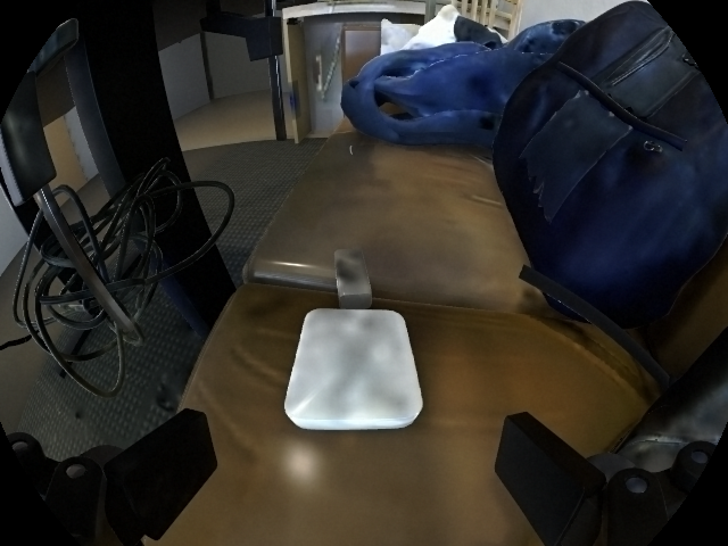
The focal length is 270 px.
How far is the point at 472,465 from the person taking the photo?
117 mm

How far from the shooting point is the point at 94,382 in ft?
1.659

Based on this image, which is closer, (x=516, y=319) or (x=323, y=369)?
(x=323, y=369)

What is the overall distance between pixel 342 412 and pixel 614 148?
0.938 ft

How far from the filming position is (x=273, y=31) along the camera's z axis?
18.0cm

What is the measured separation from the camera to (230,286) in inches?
14.58

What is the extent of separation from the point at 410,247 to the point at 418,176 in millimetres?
120

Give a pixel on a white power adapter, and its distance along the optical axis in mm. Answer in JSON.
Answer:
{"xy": [370, 348], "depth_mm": 153}

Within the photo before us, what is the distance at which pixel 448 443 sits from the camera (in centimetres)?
12.9

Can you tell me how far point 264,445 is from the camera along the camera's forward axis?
0.417 feet

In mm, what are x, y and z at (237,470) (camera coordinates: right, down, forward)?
(-73, 114, 115)

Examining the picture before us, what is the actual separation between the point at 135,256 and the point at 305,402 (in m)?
1.171

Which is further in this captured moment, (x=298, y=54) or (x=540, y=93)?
(x=298, y=54)

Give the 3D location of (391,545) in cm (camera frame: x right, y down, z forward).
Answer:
(1.4, 13.6, 8.6)

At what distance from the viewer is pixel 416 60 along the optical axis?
0.304m

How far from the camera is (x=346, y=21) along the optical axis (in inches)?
46.81

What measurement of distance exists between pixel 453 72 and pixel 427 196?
19.1 centimetres

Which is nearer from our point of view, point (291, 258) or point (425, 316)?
point (425, 316)
